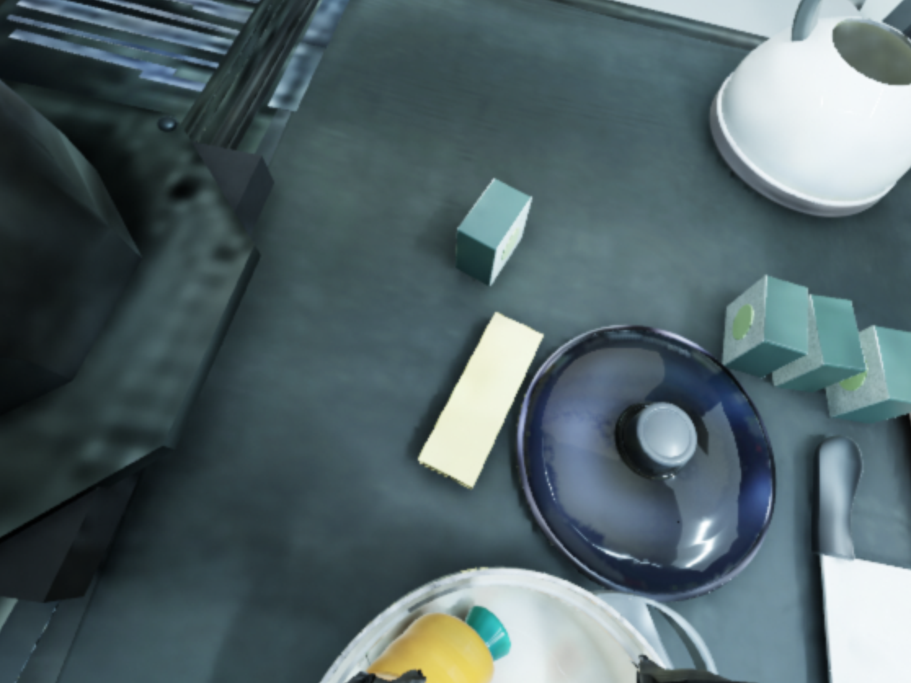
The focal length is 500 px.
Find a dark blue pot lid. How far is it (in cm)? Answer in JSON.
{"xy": [640, 455], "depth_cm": 20.6}
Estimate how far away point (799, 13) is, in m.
0.271
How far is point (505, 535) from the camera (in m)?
0.210
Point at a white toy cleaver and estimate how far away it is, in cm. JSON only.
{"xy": [902, 646], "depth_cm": 20.3}
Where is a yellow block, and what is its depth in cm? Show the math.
Position in the image: (475, 394)
Opposite edges: (444, 475), (519, 323)
Span in pixels = √((519 − 444)² + (475 − 323)²) = 169 px
True span ≈ 7.6 cm
Depth = focal length × true span ÷ span in pixels = 500 × 7.6 ÷ 169 = 22.5 cm
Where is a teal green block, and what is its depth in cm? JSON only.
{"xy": [830, 365], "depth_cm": 22.1}
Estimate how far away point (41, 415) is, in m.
0.172
